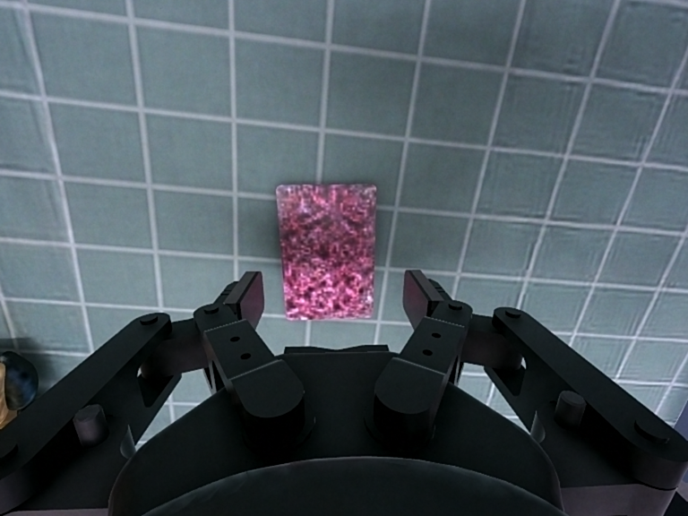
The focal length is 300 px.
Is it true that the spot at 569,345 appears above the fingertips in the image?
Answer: Nope
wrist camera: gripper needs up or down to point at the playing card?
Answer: Up
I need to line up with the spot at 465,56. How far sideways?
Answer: Right: 7 cm
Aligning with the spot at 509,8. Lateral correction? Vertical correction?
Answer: Right: 9 cm / up: 13 cm
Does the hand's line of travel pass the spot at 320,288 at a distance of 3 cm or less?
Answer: Yep
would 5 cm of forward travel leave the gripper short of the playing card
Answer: Nope
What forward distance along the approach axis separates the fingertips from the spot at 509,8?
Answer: Approx. 4 cm
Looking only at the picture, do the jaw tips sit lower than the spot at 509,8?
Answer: Yep
